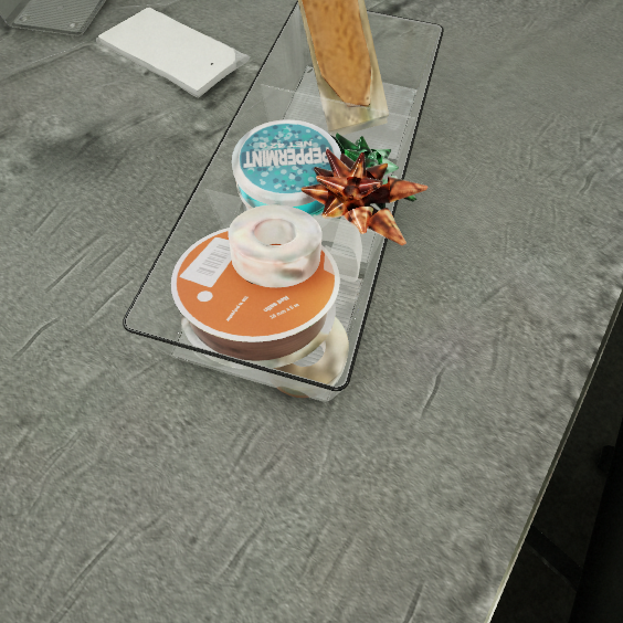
The surface at 145,189 is at a depth of three hundred forty-three millimetres.
Given the copper-brown bow at 341,188 and the white flat rectangle at 172,51, the farther one from the lens is the white flat rectangle.
Along the camera's viewing axis, the surface at 22,154 is three hundred fifty-nine millimetres out.
